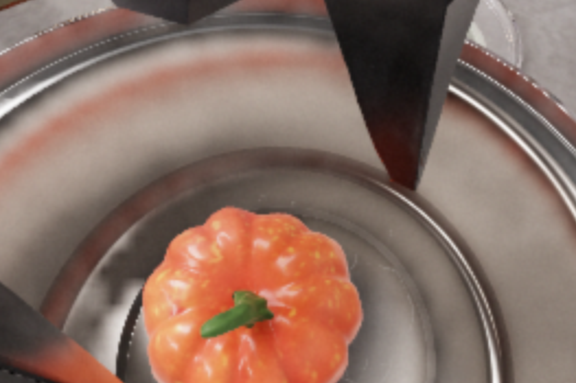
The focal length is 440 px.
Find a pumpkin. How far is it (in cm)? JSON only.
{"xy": [226, 342], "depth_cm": 13.8}
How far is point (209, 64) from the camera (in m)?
0.178
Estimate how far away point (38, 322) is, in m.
0.082
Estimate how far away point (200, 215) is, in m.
0.218
